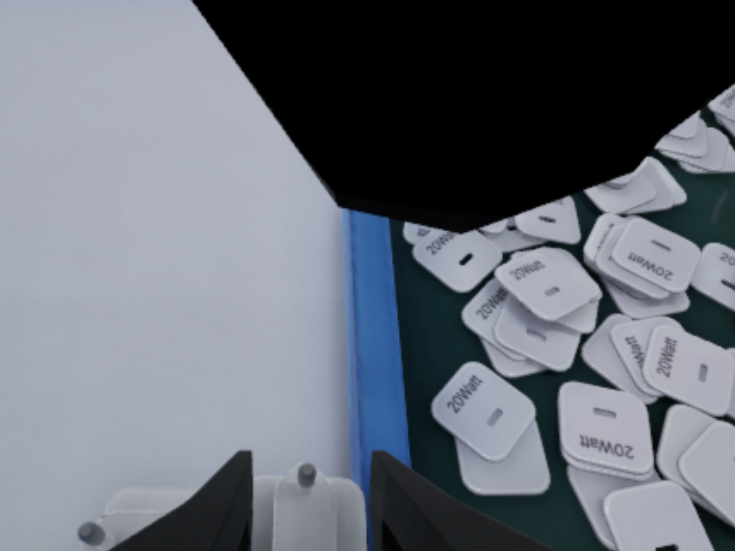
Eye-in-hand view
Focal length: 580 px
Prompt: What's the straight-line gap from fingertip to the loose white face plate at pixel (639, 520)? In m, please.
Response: Estimated at 0.140 m.

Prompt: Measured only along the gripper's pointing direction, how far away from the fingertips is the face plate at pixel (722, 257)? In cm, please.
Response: Around 14.3 cm to go.

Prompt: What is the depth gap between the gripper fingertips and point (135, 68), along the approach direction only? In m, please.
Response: Approximately 0.228 m.

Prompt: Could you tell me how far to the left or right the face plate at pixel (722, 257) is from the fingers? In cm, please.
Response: 18.8 cm to the right or so.

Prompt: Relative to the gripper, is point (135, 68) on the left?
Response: Yes

